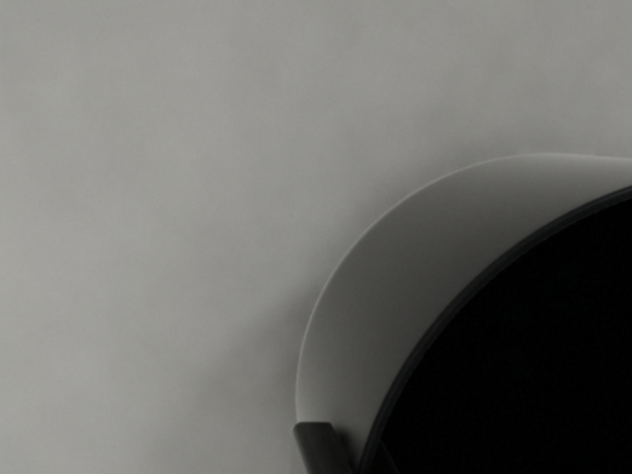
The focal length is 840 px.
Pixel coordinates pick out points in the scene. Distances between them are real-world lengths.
Q: Checking: how far is the spot at pixel (x=61, y=251) from the spot at pixel (x=19, y=349)?
A: 3.2 cm.
Q: Depth of the spot at pixel (x=342, y=182) from the viewer?
A: 24.5 cm.
Q: Please compare the spot at pixel (x=19, y=349) and the spot at pixel (x=464, y=273) and say which is nearer to the camera.
A: The spot at pixel (x=464, y=273).
Q: Between the spot at pixel (x=380, y=389) and the spot at pixel (x=599, y=376), which is at greater depth?
A: The spot at pixel (x=599, y=376).
Q: How far is the spot at pixel (x=61, y=251) from me, looking through this camera?
A: 23.2 cm.
Q: How far from the camera would you say the spot at pixel (x=75, y=33) is?
A: 22.2 cm.
Q: Estimate the distance that separates the spot at pixel (x=380, y=389) and the spot at pixel (x=599, y=376).
A: 12.2 cm.
Q: What's the distance between the spot at pixel (x=75, y=33) and the spot at pixel (x=464, y=273)?
A: 13.4 cm.
